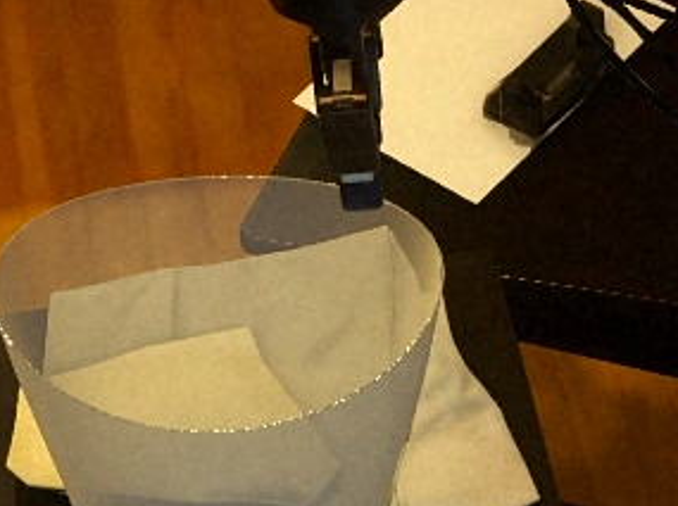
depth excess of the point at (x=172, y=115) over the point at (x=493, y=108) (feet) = 2.2
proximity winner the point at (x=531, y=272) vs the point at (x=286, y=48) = point at (x=531, y=272)
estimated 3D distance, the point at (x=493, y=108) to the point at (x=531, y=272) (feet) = 0.6
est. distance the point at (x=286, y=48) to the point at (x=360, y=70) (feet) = 5.9
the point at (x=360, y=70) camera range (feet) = 4.8
